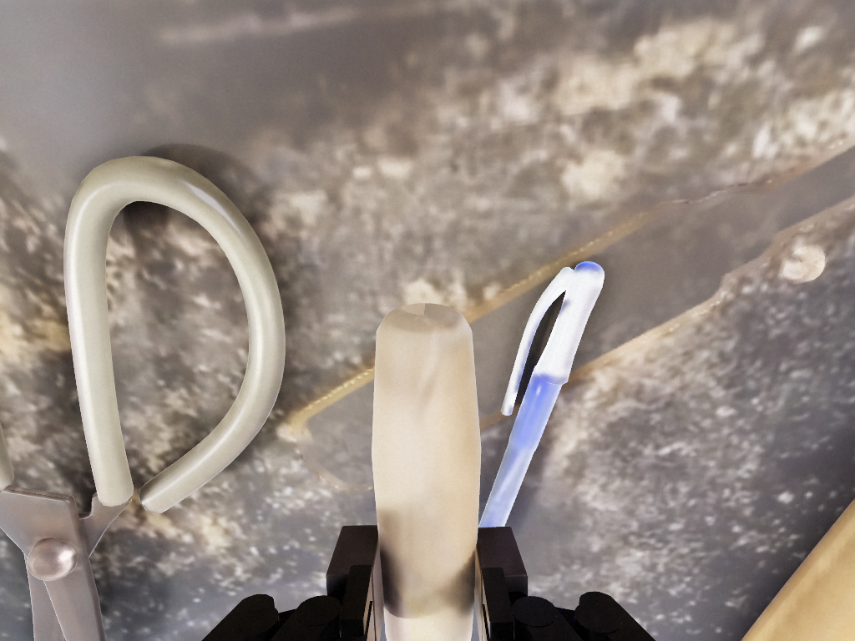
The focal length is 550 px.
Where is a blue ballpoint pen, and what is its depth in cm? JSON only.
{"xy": [509, 473], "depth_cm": 16.6}
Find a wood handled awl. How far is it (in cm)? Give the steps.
Position in the image: (414, 567)
Opposite edges: (373, 471), (480, 471)
Apparent span = 480 - 373 = 107 px
Actual span ≈ 1.9 cm
Distance from the camera = focal length · actual span / apparent span = 550 · 1.9 / 107 = 9.8 cm
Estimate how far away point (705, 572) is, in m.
0.196
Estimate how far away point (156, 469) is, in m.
0.184
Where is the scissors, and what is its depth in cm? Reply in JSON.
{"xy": [68, 547], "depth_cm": 17.2}
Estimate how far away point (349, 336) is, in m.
0.159
